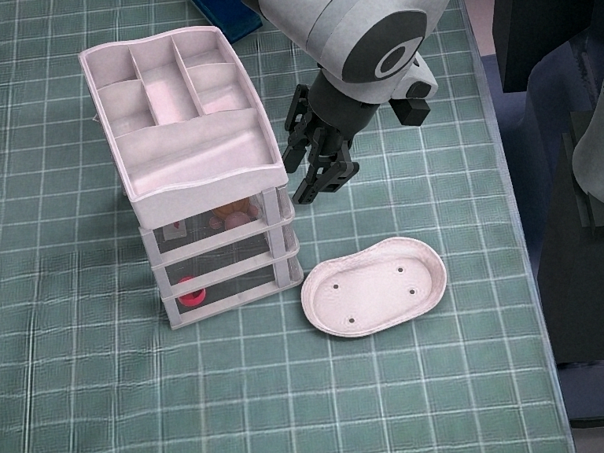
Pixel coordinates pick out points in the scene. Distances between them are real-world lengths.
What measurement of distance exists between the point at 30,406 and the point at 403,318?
0.415 m

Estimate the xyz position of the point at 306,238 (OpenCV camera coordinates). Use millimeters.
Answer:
(5, 14, 1333)

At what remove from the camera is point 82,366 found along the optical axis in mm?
1258

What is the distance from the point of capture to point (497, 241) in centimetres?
131.1

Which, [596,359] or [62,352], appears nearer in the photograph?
[62,352]

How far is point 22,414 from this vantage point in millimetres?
1230

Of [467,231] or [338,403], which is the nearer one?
[338,403]

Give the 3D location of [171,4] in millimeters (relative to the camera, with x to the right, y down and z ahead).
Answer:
(-179, -306, 1574)

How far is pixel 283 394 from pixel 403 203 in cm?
28.2

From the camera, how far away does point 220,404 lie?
121.9 cm

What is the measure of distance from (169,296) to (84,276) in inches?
6.04

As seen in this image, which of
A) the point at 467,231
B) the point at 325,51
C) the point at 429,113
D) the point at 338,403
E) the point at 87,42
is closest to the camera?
the point at 325,51

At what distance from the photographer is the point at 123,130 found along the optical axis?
1201 mm

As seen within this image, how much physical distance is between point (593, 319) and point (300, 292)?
433mm

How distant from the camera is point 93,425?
121.6 centimetres

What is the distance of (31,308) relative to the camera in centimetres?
130.6

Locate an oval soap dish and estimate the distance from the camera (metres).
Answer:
(411, 289), 1.278 metres

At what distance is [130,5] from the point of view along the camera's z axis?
1579mm

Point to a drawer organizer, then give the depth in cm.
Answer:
(220, 191), 111.8 cm
